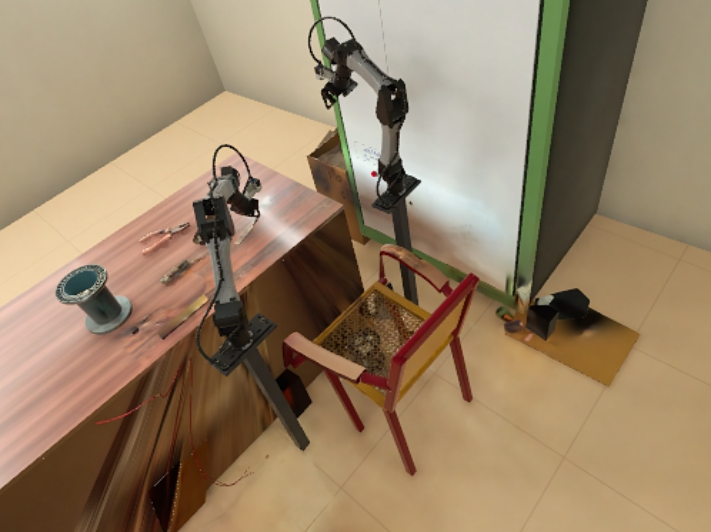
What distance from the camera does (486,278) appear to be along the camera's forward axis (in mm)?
2247

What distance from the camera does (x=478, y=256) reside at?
2.174 meters

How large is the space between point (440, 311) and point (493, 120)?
2.298 feet

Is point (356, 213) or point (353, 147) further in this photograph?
point (356, 213)

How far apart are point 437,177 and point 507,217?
330mm

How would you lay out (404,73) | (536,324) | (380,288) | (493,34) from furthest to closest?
(536,324) > (380,288) > (404,73) > (493,34)

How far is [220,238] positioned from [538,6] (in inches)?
43.36

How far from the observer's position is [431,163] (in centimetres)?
198.9

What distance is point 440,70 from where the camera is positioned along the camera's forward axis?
1.657 metres

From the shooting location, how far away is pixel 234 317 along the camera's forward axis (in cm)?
146.3

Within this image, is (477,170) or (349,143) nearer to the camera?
(477,170)

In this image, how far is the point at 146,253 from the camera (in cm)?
191.8

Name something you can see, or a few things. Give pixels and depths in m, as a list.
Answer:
- black faceted block [566, 305]: 2.201 m
- flat brown cardboard [600, 345]: 2.162 m
- large grey blue spool [100, 301]: 1.637 m
- black box [541, 321]: 2.155 m

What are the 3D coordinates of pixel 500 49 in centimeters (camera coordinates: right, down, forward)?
(43.2, -64.8, 145.3)

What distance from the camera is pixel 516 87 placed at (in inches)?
59.13

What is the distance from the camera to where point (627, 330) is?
218.8 centimetres

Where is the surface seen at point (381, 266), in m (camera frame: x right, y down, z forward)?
(0.106, 0.000, 1.999)

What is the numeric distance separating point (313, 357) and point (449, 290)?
50.2 cm
